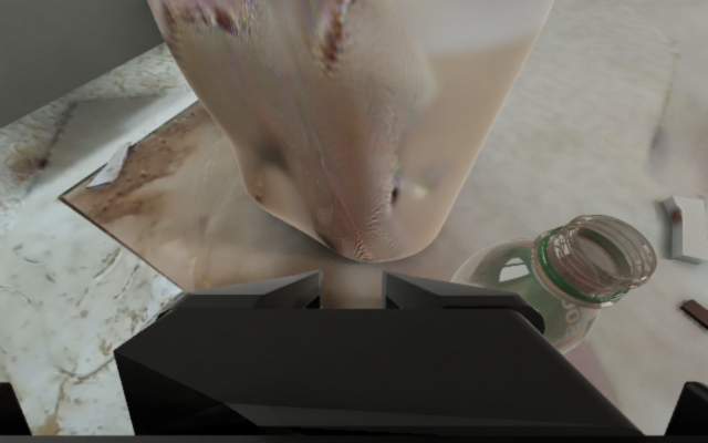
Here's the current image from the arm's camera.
Q1. Give me the direct distance from point [342, 8] to the white angular block seen at [695, 253]. (in m) Digits only.
A1. 0.451

Q2. Checking: how far is point [427, 28] from my camera right now (m)? Digits only.
A2. 0.102

Q3. Please tell me whether the white scrap seen at [110, 176] or the white angular block seen at [695, 253] is farther from the camera.
A3. white scrap

